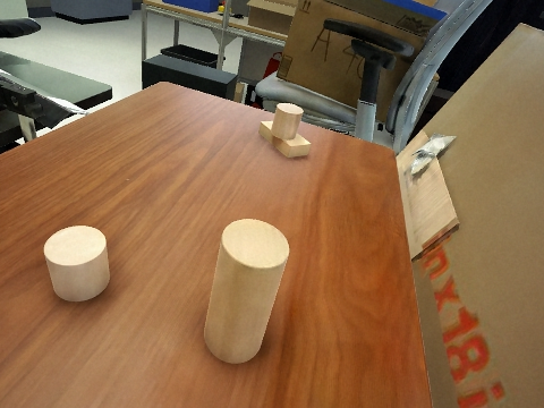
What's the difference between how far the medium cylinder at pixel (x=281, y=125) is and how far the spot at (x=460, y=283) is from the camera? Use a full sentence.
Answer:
The range offset of the medium cylinder at pixel (x=281, y=125) beyond the spot at (x=460, y=283) is 0.107 meters.
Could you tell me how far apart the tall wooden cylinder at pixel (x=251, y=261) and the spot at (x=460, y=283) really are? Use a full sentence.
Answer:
In the real scene, the tall wooden cylinder at pixel (x=251, y=261) and the spot at (x=460, y=283) are separated by 0.172 meters, point to point.
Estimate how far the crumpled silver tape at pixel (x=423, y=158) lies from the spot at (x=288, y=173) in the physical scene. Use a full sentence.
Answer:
The Euclidean distance from the spot at (x=288, y=173) to the crumpled silver tape at pixel (x=423, y=158) measures 0.178 meters.
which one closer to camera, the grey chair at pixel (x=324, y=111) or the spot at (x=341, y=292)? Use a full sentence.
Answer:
Between the grey chair at pixel (x=324, y=111) and the spot at (x=341, y=292), the lens is nearest to the spot at (x=341, y=292).
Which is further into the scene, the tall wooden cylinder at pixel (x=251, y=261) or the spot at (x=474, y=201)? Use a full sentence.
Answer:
Checking the tall wooden cylinder at pixel (x=251, y=261) against the spot at (x=474, y=201), the farther from the camera turns out to be the spot at (x=474, y=201).
